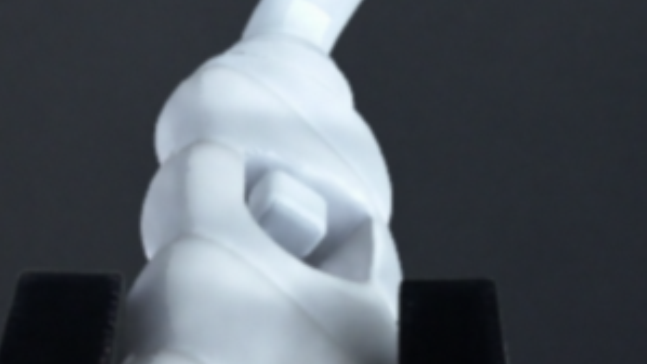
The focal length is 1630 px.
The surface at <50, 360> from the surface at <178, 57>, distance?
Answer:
23.1 inches
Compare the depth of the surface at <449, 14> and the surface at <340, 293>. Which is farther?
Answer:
the surface at <449, 14>
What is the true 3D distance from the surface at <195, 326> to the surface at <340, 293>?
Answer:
0.6 inches
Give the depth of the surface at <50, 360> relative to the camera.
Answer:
4.0 inches
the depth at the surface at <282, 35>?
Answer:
6.1 inches
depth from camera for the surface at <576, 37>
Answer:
26.8 inches
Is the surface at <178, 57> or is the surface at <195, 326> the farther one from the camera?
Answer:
the surface at <178, 57>
